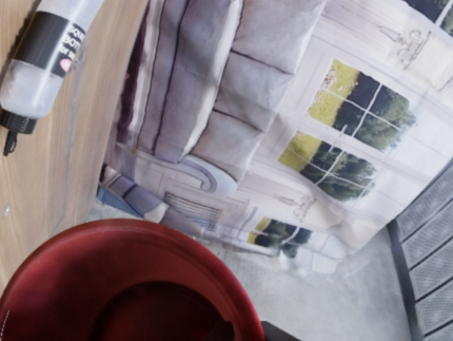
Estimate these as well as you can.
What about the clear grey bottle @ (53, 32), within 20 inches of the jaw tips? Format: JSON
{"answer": true}
